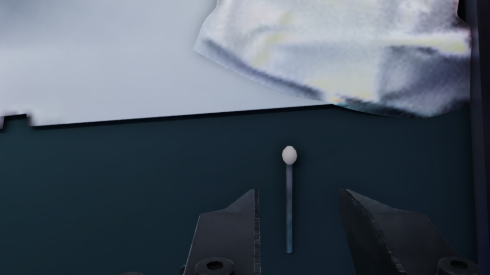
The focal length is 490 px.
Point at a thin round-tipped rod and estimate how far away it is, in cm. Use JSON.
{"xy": [289, 157], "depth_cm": 18.5}
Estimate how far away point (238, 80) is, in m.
0.187
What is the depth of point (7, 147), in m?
0.191
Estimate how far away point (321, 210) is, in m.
0.191
